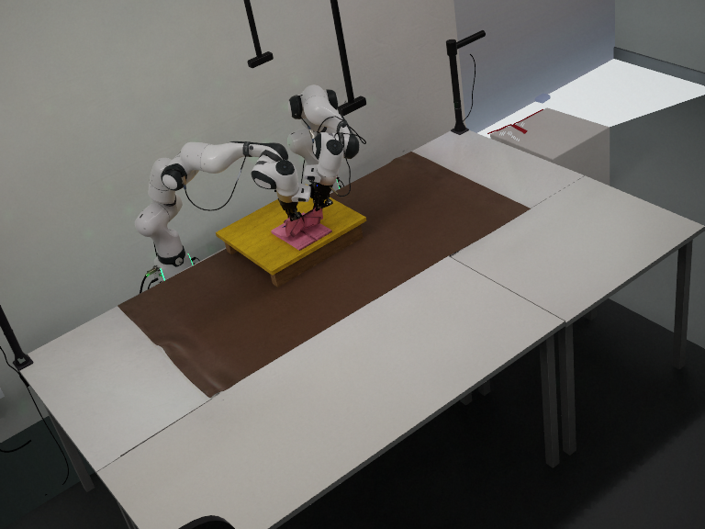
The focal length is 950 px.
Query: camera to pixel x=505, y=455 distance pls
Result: 3.96 meters.
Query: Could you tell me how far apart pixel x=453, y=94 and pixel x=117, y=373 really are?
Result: 2.10 meters.
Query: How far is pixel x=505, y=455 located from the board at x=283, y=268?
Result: 1.21 meters.
